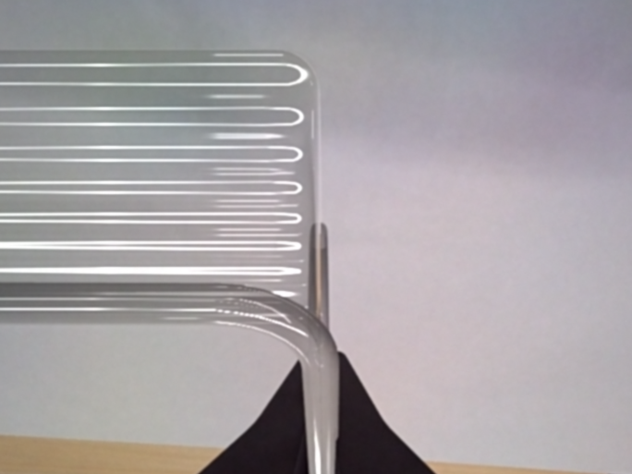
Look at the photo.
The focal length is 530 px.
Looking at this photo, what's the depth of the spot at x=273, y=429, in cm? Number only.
7.5
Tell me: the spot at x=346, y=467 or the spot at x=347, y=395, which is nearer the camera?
spot at x=346, y=467
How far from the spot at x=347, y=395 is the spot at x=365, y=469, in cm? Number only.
2.2
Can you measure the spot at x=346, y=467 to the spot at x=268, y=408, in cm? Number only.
2.1
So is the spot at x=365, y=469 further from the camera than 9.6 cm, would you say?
no
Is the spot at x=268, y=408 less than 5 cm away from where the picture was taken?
no
